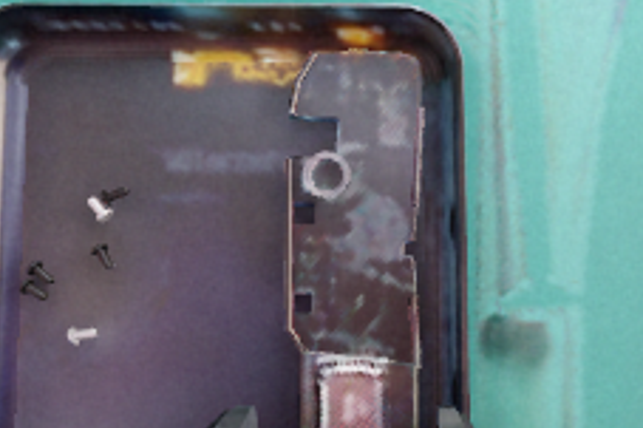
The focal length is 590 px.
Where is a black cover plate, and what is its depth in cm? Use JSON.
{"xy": [380, 347], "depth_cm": 9.1}
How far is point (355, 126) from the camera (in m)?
0.093
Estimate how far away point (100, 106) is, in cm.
9.6
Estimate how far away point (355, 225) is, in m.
0.092
